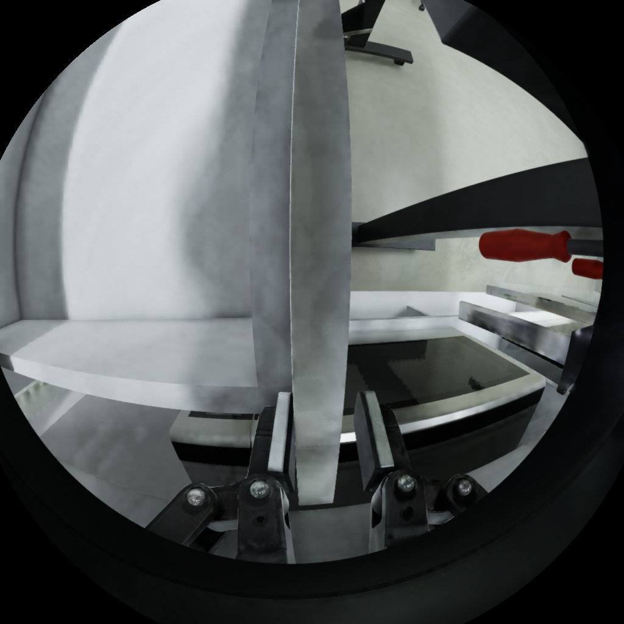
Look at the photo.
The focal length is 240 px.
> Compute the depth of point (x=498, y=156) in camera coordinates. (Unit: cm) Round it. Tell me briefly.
Approximately 85 centimeters.
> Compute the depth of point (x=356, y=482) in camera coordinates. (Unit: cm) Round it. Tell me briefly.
Approximately 22 centimeters.
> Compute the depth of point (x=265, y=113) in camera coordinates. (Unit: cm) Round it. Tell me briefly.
Approximately 8 centimeters.
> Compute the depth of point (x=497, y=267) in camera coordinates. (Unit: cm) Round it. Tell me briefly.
Approximately 101 centimeters.
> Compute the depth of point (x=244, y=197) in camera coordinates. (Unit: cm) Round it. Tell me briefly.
Approximately 19 centimeters.
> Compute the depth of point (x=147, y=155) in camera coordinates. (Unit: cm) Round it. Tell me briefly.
Approximately 17 centimeters.
